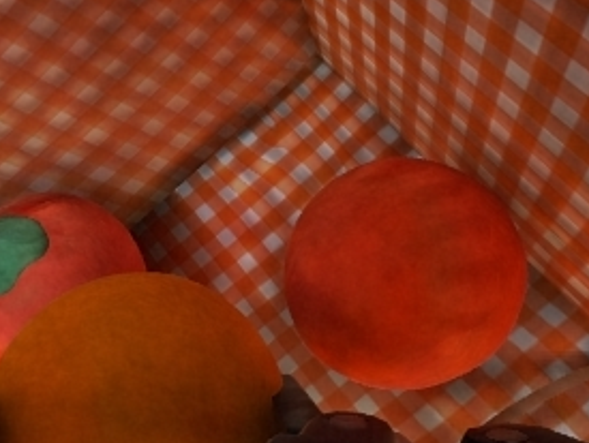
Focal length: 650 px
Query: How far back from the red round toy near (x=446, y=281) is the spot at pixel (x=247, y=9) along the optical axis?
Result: The spot at pixel (x=247, y=9) is 3.8 centimeters farther back.
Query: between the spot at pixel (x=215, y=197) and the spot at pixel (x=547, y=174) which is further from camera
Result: The spot at pixel (x=215, y=197) is deeper.
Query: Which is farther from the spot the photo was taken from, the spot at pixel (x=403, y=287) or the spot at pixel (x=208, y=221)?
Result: The spot at pixel (x=208, y=221), it's more distant.
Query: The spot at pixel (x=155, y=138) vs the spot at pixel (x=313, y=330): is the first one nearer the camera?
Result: No.
